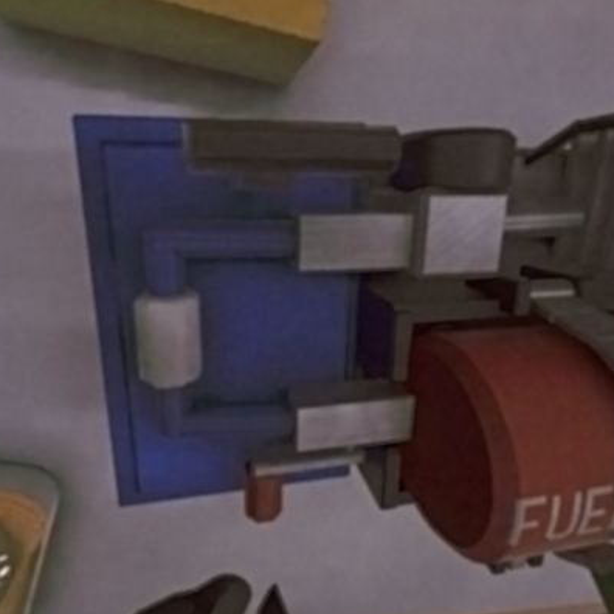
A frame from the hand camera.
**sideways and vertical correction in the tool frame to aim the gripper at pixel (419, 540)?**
right by 0.114 m, then down by 0.157 m

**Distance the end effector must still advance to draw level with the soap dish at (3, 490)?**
about 0.092 m

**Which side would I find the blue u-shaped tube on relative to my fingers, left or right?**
left

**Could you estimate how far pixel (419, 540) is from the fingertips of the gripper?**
about 0.253 m

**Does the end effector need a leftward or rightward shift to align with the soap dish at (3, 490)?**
left

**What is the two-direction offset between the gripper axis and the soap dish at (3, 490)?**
left by 0.139 m, then down by 0.047 m

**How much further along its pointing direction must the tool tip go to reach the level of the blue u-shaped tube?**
about 0.025 m

